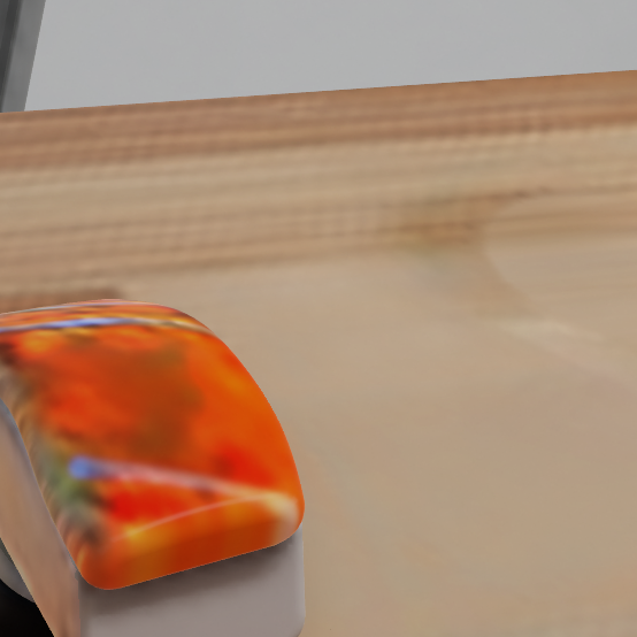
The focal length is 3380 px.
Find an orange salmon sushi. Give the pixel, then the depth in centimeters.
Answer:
[184, 462], 40.1 centimeters

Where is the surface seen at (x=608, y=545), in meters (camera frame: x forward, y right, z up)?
(0.487, 0.042, -0.033)

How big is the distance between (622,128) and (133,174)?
0.301 ft

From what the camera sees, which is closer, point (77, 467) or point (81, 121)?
point (77, 467)

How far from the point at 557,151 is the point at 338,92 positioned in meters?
0.038

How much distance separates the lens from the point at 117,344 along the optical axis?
41.3 cm

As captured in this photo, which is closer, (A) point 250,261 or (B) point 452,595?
(B) point 452,595

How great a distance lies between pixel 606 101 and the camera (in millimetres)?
582

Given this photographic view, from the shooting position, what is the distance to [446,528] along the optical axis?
1.582 ft

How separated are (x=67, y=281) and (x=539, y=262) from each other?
7.9 centimetres

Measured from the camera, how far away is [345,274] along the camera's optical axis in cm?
52.6

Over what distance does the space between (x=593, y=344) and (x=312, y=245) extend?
0.153 feet

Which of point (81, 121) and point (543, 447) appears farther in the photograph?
point (81, 121)

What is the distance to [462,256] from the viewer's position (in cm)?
53.6

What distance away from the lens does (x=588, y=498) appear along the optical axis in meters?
0.494

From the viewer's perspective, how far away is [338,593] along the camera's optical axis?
1.529 ft

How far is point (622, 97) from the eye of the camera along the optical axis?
0.585 m

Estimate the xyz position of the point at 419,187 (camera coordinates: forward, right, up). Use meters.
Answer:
(0.549, 0.016, 0.021)
